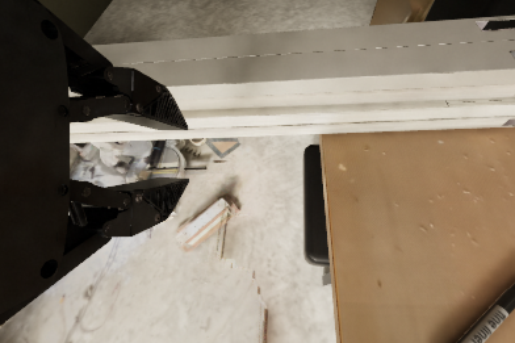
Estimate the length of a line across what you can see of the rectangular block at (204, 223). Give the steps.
Physical size: about 28.5 cm
Endpoints: (180, 243), (228, 206)
Size in pixels = sqrt((228 - 180)^2 + (243 - 206)^2) = 61 px
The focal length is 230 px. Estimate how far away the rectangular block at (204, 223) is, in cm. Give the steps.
Distance from the camera = focal length * physical size / size in pixels = 230 * 28.5 / 61 = 107.5 cm
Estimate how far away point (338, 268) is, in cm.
23.0
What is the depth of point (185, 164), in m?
1.43
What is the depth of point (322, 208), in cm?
101.2
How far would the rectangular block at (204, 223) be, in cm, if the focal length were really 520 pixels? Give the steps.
Distance from the camera = focal length * physical size / size in pixels = 520 * 28.5 / 61 = 243.0 cm
